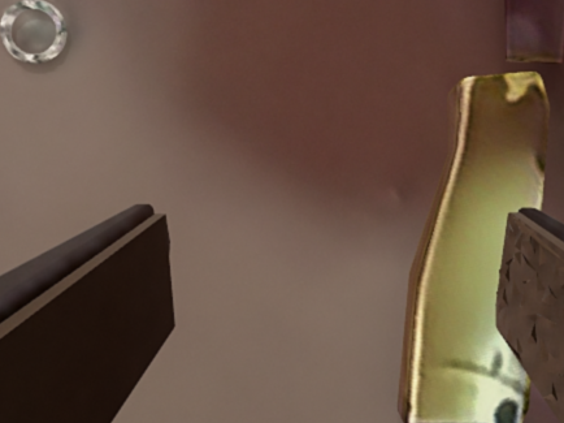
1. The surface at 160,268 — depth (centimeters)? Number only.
8.4
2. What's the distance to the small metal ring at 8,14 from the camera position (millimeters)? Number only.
160
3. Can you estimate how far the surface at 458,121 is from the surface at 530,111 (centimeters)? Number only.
2.4
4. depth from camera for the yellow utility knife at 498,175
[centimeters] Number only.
13.1
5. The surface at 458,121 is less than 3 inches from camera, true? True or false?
False
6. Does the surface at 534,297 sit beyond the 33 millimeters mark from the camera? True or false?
True
